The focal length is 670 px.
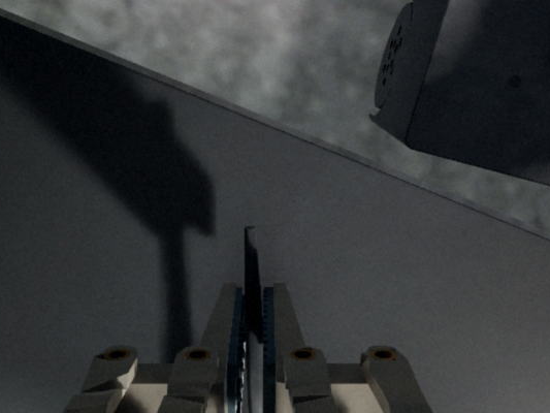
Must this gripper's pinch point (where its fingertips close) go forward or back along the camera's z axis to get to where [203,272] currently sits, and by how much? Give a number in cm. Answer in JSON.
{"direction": "forward", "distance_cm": 2.3}

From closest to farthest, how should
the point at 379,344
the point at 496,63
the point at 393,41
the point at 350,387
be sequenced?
the point at 350,387 → the point at 379,344 → the point at 496,63 → the point at 393,41

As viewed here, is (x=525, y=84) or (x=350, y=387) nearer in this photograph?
(x=350, y=387)

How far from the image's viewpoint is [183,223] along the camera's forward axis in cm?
23.2

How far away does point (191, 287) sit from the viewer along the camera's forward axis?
0.779 ft

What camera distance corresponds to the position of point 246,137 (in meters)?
0.225

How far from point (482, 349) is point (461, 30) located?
1.574 ft

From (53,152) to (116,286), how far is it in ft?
0.170

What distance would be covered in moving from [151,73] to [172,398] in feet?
0.429

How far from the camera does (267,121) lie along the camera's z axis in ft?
0.773

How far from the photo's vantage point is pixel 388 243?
0.769 feet

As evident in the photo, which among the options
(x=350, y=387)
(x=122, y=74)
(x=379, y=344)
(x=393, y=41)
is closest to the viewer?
(x=350, y=387)

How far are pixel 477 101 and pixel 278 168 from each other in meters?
0.496

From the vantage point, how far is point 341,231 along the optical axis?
0.765ft

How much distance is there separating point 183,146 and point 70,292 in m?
0.067

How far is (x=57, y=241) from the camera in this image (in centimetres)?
23.3

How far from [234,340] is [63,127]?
0.100 m

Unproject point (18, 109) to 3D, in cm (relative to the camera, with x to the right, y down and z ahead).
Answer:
(-8.6, -3.2, 22.2)

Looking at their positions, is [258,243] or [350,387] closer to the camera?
[350,387]

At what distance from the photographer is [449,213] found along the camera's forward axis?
0.232m

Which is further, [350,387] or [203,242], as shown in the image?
[203,242]

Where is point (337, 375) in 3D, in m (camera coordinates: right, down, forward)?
(0.014, 0.038, 0.152)

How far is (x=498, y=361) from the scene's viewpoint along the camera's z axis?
0.805 ft

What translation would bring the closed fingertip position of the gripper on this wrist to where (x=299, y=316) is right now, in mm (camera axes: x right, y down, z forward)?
(15, 4, 27)

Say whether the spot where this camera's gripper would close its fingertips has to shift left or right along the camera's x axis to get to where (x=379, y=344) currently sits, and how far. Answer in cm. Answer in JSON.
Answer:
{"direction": "right", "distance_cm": 4.4}

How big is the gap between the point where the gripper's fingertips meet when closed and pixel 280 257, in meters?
0.029

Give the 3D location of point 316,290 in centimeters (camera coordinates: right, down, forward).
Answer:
(1.5, 3.0, 23.8)
